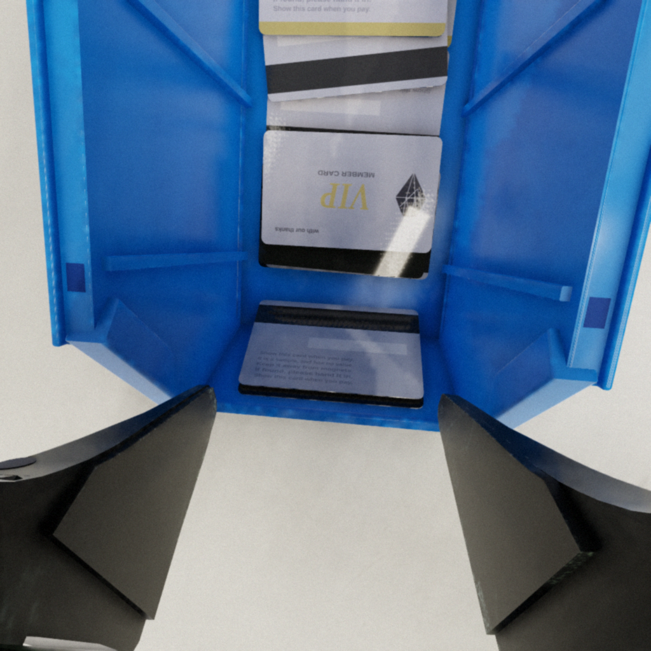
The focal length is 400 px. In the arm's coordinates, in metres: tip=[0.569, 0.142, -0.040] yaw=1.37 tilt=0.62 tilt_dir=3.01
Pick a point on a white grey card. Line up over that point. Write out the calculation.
White grey card: at (346, 360)
Where the gripper would land: (333, 347)
Error right in the image ≈ 0.007 m
Error up in the image ≈ -0.005 m
Image right, in the arm's axes = (cos(yaw), sin(yaw)) = (cos(1.37), sin(1.37)) = (0.199, 0.980)
Image up, in the arm's axes = (-sin(yaw), cos(yaw)) = (-0.980, 0.199)
Move = error right · image right + error up · image up = 0.007 · (0.199, 0.980) + (-0.005) · (-0.980, 0.199) = (0.006, 0.006) m
New position = tip + move = (0.569, 0.142) + (0.006, 0.006) = (0.575, 0.148) m
Length of the move = √(0.006² + 0.006²) = 0.008 m
Lined up already (within 0.02 m)? 0.008 < 0.02, so yes
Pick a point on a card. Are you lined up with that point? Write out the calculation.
Card: at (343, 66)
Where the gripper would land: (333, 347)
Error right in the image ≈ 0.000 m
Error up in the image ≈ 0.133 m
Image right, in the arm's axes = (cos(yaw), sin(yaw)) = (cos(1.37), sin(1.37)) = (0.199, 0.980)
Image up, in the arm's axes = (-sin(yaw), cos(yaw)) = (-0.980, 0.199)
Move = error right · image right + error up · image up = 0.000 · (0.199, 0.980) + 0.133 · (-0.980, 0.199) = (-0.130, 0.026) m
New position = tip + move = (0.569, 0.142) + (-0.130, 0.026) = (0.439, 0.168) m
Length of the move = √((-0.130)² + 0.026²) = 0.133 m
Lined up (within 0.02 m)? 0.133 ≥ 0.02, so no
